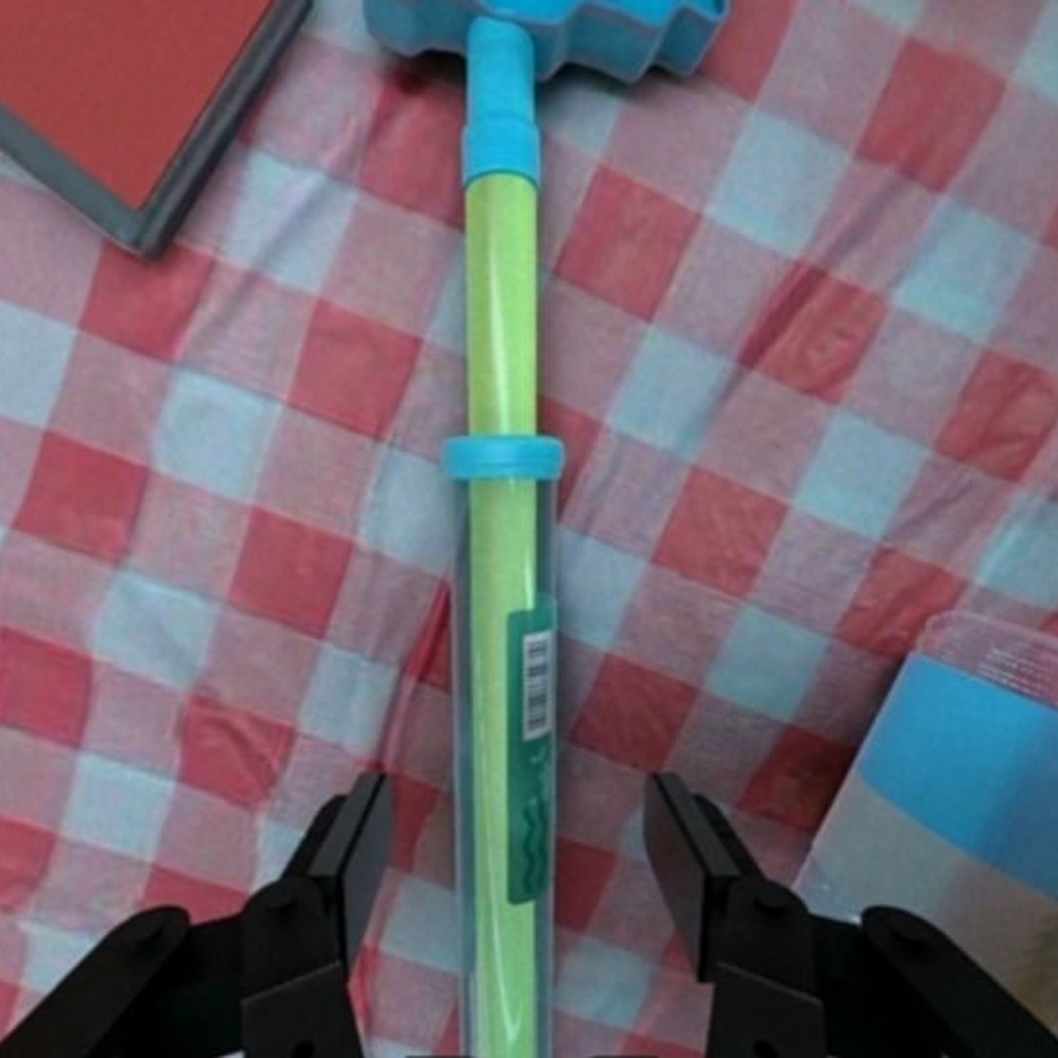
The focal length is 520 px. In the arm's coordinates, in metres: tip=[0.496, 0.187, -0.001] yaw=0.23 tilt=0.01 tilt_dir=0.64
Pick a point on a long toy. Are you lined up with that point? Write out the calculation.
Long toy: pixel (513, 932)
Where the gripper would land: (517, 791)
Gap right in the image ≈ -0.001 m
Gap up in the image ≈ -0.042 m
Image right, in the arm's axes = (cos(yaw), sin(yaw)) = (cos(0.23), sin(0.23)) = (0.974, 0.228)
Image up, in the arm's axes = (-sin(yaw), cos(yaw)) = (-0.228, 0.974)
Move = gap right × image right + gap up × image up = -0.001 × (0.974, 0.228) + (-0.042) × (-0.228, 0.974) = (0.009, -0.041) m
New position = tip + move = (0.496, 0.187) + (0.009, -0.041) = (0.505, 0.146) m
Distance to move = √(0.009² + (-0.041)²) = 0.042 m
Lined up (within 0.02 m)? 0.042 ≥ 0.02, so no
